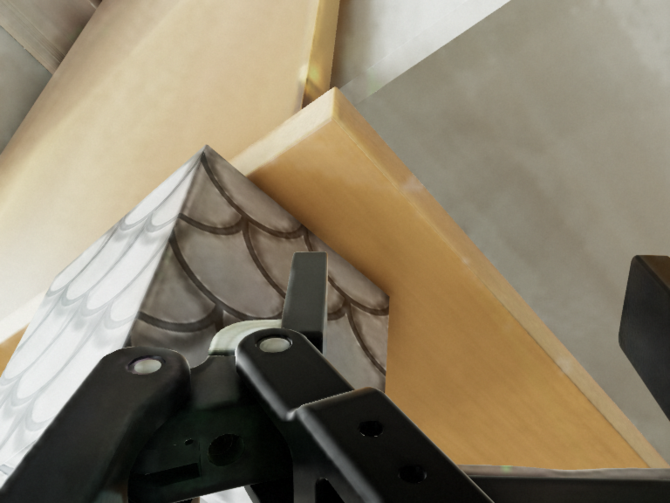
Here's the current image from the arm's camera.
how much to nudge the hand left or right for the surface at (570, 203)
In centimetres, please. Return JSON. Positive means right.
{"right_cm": 14.1}
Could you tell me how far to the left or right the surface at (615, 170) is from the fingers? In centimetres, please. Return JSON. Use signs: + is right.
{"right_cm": 16.7}
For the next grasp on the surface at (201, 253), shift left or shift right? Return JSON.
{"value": "left"}
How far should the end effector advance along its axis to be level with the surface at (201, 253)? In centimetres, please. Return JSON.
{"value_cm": 8.8}
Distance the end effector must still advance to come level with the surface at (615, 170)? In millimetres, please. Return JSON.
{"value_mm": 383}
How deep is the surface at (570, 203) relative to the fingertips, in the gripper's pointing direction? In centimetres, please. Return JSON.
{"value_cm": 39.4}
